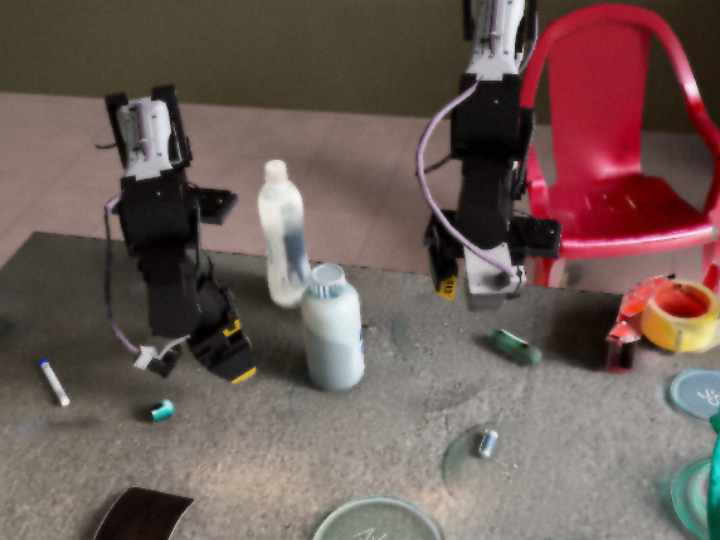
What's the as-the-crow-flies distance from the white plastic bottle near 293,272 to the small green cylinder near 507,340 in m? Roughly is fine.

Around 0.3 m.

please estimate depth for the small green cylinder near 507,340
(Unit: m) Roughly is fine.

Close to 1.2 m.

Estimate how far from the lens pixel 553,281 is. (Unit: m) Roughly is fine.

It's 2.1 m away.

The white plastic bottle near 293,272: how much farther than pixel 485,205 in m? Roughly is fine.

About 0.3 m further away.

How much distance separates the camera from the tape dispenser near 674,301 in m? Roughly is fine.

I'd estimate 1.2 m.

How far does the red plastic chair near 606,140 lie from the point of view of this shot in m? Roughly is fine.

The depth is 2.3 m.

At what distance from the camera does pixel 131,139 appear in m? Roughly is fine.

Its depth is about 1.1 m.

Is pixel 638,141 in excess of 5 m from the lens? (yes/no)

no

